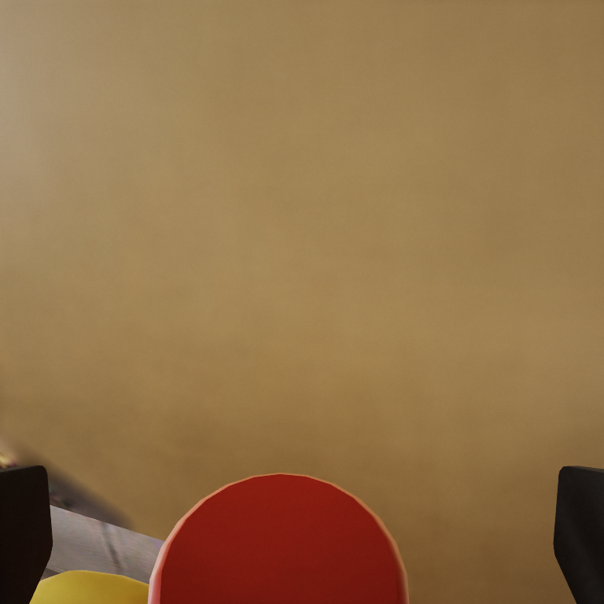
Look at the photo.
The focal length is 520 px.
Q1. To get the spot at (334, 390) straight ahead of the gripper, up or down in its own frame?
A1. down

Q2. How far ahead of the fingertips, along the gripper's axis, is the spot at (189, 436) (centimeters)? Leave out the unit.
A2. 13.1

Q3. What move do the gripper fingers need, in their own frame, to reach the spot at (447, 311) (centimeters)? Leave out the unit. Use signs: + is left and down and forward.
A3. -4.1, -1.7, 7.4

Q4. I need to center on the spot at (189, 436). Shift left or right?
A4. left

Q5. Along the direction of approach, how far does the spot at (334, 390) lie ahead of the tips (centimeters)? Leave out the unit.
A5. 9.8

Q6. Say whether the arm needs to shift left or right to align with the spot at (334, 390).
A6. right

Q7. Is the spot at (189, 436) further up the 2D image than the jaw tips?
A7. yes

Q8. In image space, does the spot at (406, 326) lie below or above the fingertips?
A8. above

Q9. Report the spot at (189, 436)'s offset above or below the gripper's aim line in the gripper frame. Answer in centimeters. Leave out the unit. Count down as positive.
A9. 4.5

